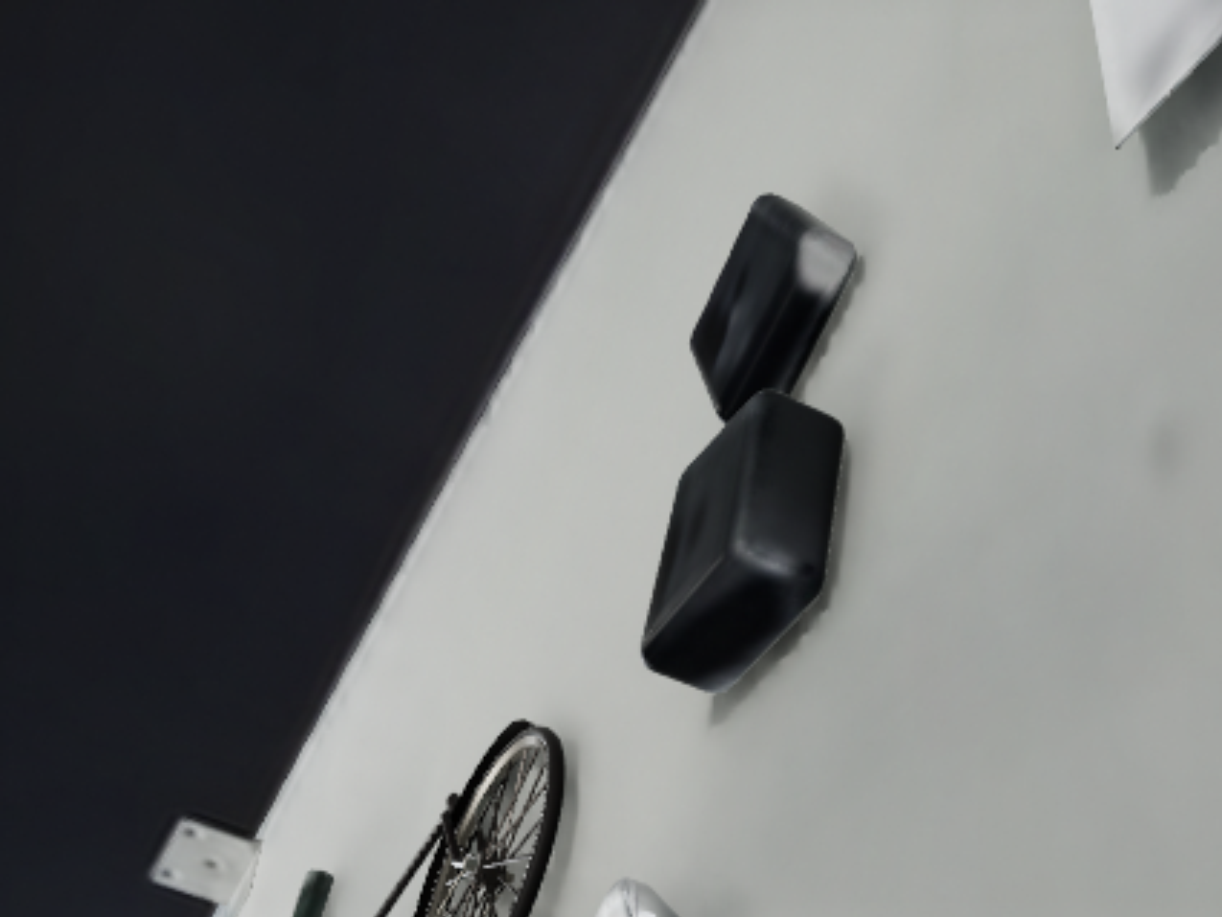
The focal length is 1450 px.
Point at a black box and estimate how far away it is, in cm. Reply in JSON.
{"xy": [754, 564], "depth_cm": 22.4}
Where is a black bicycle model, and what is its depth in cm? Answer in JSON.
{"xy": [504, 748], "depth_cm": 34.2}
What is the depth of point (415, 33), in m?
0.495
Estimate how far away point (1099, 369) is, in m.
0.182
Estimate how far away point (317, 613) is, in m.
0.627
